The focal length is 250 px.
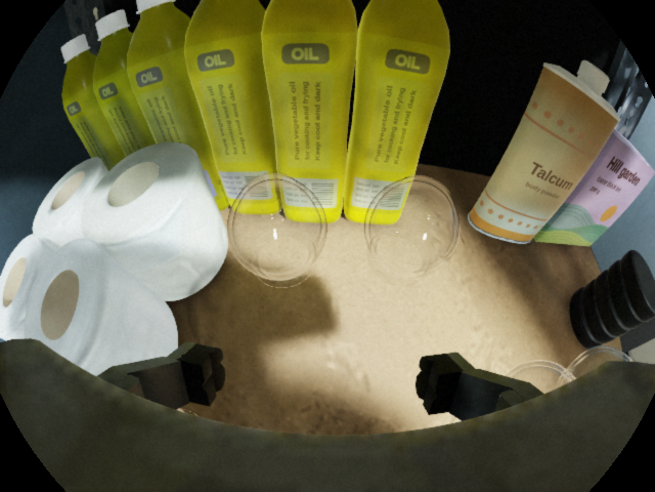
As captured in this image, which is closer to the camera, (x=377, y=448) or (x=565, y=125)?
(x=377, y=448)

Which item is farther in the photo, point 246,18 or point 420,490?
point 246,18

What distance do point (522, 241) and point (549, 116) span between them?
16.2 centimetres

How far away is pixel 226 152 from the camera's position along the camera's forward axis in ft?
0.593

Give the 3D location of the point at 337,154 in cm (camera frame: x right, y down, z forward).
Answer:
(0.7, -6.8, 17.4)

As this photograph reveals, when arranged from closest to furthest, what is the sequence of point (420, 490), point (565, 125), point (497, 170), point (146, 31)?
point (420, 490) < point (146, 31) < point (565, 125) < point (497, 170)

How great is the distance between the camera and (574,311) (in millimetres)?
172

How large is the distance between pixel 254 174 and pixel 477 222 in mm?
236

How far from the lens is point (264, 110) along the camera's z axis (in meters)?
0.158

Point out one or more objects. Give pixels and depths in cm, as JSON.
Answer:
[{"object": "toilet roll", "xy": [175, 259], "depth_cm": 15.5}, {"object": "tan powder container", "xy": [576, 125], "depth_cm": 10.9}, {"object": "clear cup", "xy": [429, 227], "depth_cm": 14.6}]

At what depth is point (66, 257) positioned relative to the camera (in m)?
0.103

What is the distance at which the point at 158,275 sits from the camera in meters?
0.154

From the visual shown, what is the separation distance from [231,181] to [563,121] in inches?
11.51

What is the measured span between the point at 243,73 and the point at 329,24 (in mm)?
64

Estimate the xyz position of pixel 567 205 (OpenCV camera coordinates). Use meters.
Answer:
(0.269, -0.045, 0.181)

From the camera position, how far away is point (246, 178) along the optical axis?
20.4 centimetres

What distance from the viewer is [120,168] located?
5.99 inches

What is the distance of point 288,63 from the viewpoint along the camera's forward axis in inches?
4.55
